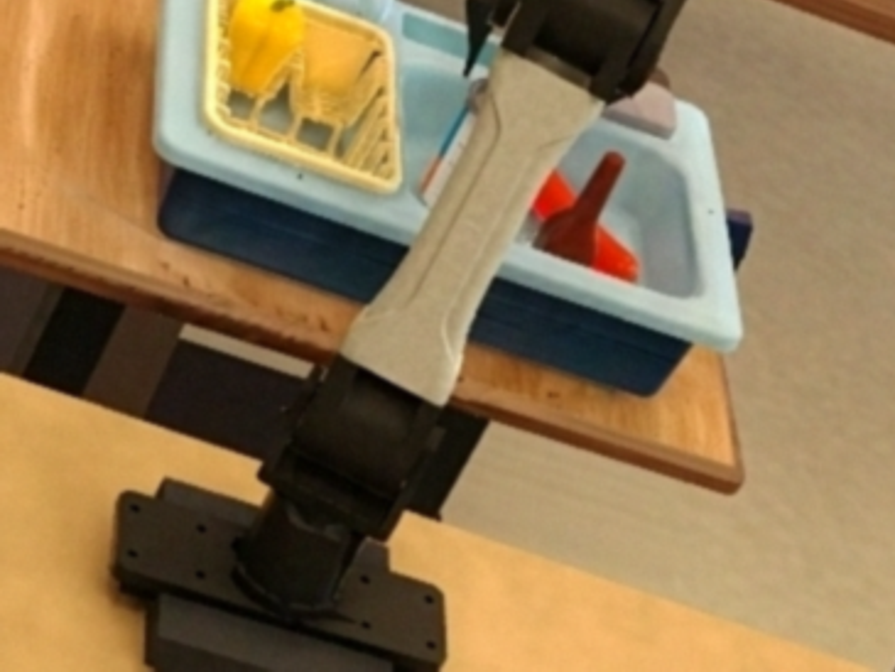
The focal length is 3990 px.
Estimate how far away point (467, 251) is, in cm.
217.7
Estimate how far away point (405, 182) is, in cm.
249.3
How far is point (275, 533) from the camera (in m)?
2.209
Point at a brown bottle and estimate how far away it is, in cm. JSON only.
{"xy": [565, 236], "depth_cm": 254.2}
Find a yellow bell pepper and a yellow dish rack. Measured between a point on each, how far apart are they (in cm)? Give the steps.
Yellow bell pepper: pixel (280, 33), depth ~ 251.4 cm
Yellow dish rack: pixel (329, 55), depth ~ 259.0 cm
Difference across the image ~ 2.5 cm
Depth difference = 259.0 - 251.4 = 7.6 cm
Total distance = sqrt(difference across the image**2 + depth difference**2) = sqrt(2.5**2 + 7.6**2) = 8.0 cm
